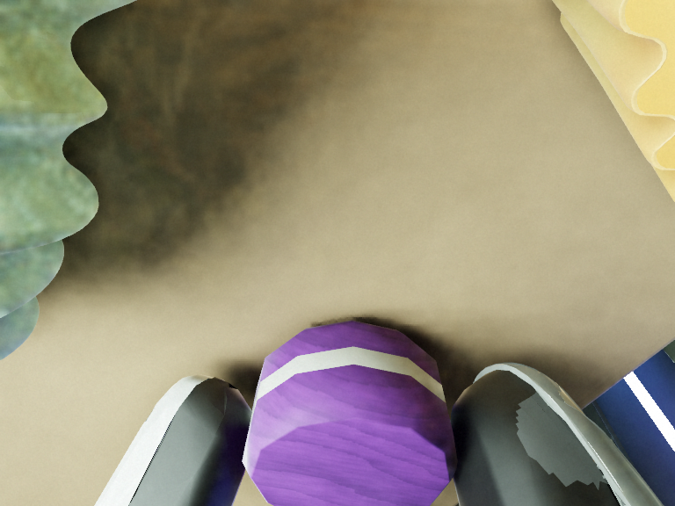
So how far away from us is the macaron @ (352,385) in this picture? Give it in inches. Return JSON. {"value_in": 2.7}
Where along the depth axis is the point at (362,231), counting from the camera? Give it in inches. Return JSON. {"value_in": 2.9}
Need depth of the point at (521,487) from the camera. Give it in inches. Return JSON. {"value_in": 2.6}
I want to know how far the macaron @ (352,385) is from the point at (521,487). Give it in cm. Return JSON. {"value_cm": 2.9}
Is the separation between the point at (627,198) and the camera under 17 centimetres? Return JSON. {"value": true}
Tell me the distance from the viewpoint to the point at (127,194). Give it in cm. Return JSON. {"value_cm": 7.0}
